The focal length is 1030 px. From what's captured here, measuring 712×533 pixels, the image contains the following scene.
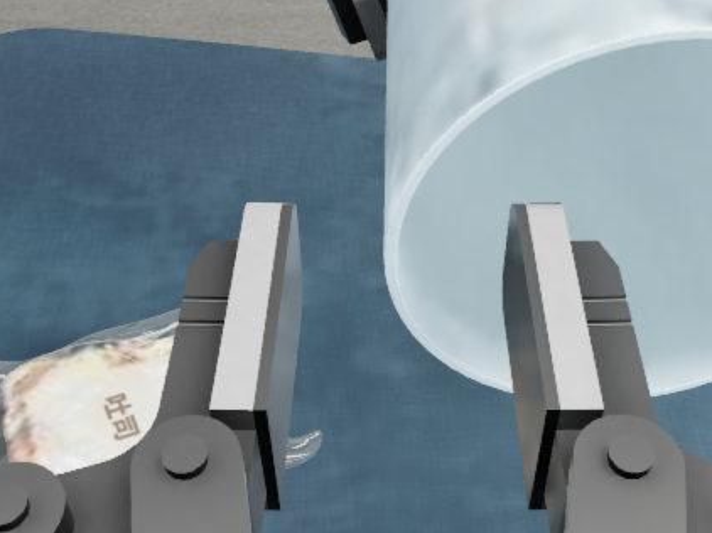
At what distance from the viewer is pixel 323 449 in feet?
1.48

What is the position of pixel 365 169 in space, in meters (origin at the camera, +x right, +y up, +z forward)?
(0.005, 0.055, 0.582)

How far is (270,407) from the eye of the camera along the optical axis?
12.3 centimetres

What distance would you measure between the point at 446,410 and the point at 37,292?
0.664ft

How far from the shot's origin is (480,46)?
13.7 cm

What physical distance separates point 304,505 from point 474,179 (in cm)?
26.2

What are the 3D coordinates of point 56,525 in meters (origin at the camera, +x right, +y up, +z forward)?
(-0.031, -0.027, 0.109)

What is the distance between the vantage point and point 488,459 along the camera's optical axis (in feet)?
1.49

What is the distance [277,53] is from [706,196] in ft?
1.62

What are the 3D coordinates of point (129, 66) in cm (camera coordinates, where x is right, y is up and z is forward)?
(-13.9, 12.2, 63.1)

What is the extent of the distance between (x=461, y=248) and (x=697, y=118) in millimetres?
56

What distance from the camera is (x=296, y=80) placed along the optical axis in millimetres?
636

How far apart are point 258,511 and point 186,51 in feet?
1.82

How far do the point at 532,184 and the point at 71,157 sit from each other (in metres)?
0.41

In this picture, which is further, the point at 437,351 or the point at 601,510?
the point at 437,351

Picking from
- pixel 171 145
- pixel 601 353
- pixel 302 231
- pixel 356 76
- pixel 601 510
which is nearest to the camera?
pixel 601 510

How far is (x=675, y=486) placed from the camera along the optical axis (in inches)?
4.35

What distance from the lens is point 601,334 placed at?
0.430 feet

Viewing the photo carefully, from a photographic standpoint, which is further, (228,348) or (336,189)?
(336,189)

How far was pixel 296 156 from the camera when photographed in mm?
586

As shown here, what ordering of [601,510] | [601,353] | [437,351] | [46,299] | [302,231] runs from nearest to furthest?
[601,510]
[601,353]
[437,351]
[46,299]
[302,231]

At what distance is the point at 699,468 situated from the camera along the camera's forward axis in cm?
11.8

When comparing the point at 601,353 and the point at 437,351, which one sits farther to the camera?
the point at 437,351
